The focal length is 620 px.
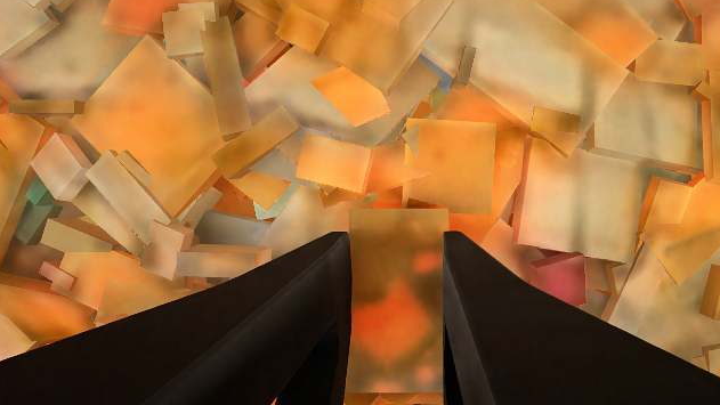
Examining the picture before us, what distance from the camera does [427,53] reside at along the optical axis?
112 mm

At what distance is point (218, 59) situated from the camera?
11.0 centimetres

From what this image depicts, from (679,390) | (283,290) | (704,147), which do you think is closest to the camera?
(679,390)

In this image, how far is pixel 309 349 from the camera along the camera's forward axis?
7.0cm

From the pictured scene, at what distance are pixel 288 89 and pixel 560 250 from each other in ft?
0.18

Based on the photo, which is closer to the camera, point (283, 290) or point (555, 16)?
point (283, 290)

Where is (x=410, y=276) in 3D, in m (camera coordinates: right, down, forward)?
(0.008, 0.012, 0.098)

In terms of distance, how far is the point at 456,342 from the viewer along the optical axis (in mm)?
60

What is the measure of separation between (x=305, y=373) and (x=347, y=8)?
2.55 inches

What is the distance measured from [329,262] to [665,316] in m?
0.07

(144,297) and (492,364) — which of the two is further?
(144,297)

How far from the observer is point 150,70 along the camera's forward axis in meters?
0.12

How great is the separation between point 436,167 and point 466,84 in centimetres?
1.6

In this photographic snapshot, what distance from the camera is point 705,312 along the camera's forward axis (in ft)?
0.36

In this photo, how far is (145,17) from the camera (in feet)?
0.39

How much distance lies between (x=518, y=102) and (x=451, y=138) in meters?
0.01

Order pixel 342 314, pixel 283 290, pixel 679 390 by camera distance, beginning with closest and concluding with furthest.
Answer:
1. pixel 679 390
2. pixel 283 290
3. pixel 342 314

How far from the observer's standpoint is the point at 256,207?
0.12 meters

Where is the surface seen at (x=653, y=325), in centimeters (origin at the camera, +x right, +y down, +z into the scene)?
(5.6, 2.3, 11.2)

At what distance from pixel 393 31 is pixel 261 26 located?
25 mm

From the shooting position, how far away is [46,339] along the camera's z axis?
129 millimetres

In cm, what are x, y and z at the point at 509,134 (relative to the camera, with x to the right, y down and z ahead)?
(2.8, -1.3, 11.1)
